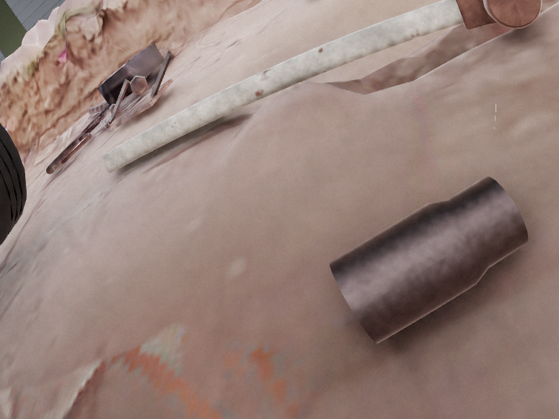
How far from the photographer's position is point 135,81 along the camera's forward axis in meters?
0.552

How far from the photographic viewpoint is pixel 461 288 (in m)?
0.083

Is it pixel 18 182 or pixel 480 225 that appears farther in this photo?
pixel 18 182

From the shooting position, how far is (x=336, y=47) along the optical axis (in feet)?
0.791

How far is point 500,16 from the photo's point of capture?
16.7 centimetres

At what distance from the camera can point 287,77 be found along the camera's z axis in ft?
0.849

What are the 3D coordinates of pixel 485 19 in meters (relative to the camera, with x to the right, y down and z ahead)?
(0.103, -0.101, 0.203)

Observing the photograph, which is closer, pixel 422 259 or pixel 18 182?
pixel 422 259

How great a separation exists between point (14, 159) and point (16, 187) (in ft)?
0.076

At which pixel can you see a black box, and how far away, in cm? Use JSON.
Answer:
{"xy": [139, 75], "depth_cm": 60.2}

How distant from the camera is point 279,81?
262 mm

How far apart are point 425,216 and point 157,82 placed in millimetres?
414

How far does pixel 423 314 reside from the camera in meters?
0.085

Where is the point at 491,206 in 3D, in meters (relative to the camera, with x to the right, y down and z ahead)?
(0.041, -0.001, 0.080)

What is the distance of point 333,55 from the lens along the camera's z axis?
0.800 ft

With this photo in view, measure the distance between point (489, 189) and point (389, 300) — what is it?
0.098ft

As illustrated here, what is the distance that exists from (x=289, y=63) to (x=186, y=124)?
8.4 centimetres

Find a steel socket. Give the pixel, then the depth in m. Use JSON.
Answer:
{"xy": [399, 293], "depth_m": 0.081}

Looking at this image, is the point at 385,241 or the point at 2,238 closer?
the point at 385,241
